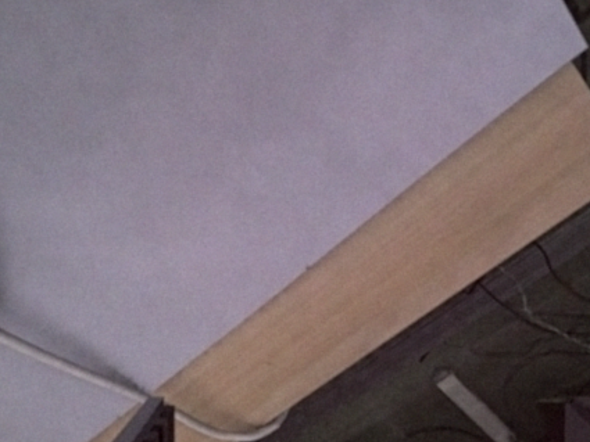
The power cord at (59, 360) is on the left or the right of the end effector?
Left.

The point at (285, 79) is on the left or the right of the end effector?
Left.

Which direction, up or down in its own view, must the hand go to point right at the point at (285, 79)?
Up.

how far forward must the claw go to be level with the point at (285, 79)
About 103 mm.

how far is the power cord at (59, 360) in front of gripper along the direction its pointing
About 143 mm.

